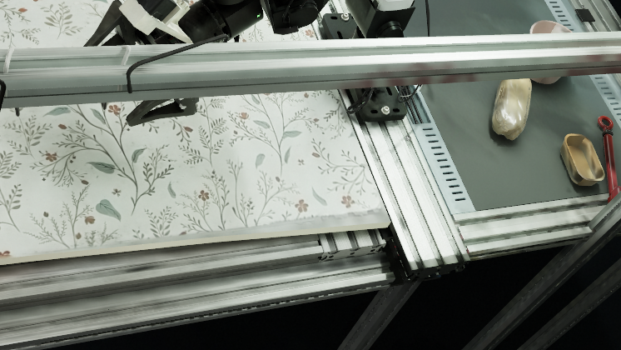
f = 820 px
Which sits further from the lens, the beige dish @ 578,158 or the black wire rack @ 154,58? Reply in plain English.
Of the black wire rack @ 154,58 and the beige dish @ 578,158, the more remote from the camera is the beige dish.
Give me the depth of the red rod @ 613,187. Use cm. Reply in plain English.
The estimated depth of the red rod @ 613,187 from the camera is 119.0 centimetres.
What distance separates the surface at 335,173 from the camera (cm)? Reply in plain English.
Seen from the camera, the surface at 335,173 lies at a depth of 108.0 centimetres.
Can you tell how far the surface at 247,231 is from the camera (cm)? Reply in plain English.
From the viewpoint of this photo, the surface at 247,231 is 99.2 centimetres away.
